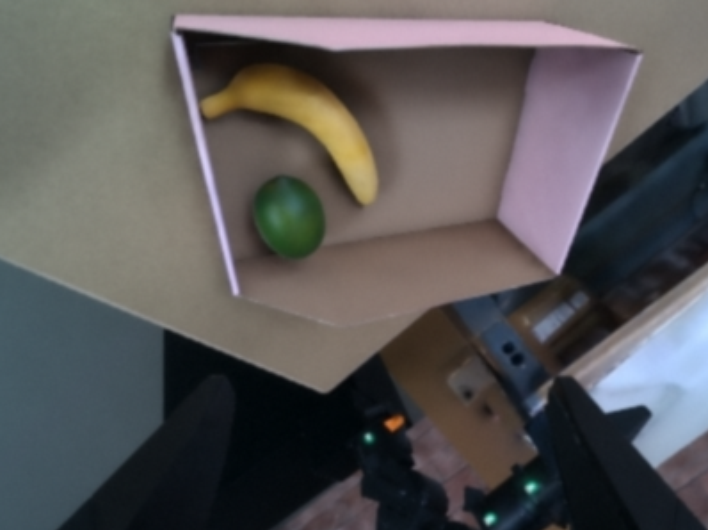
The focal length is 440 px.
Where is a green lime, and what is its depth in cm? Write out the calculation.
Pixel: (289, 198)
Endpoints: (271, 178), (310, 255)
Apparent span = √((310 − 271)² + (255 − 178)²) = 86 px
Physical span ≈ 7.1 cm
Depth = focal length × physical span / apparent span = 440 × 7.1 / 86 = 36.3 cm
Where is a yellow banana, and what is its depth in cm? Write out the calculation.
Pixel: (290, 88)
Endpoints: (231, 81), (373, 159)
Apparent span = √((373 − 231)² + (159 − 81)²) = 162 px
Physical span ≈ 12.0 cm
Depth = focal length × physical span / apparent span = 440 × 12.0 / 162 = 32.6 cm
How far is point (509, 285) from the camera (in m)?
0.430
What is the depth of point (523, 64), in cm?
41.1
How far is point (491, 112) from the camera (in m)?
0.429
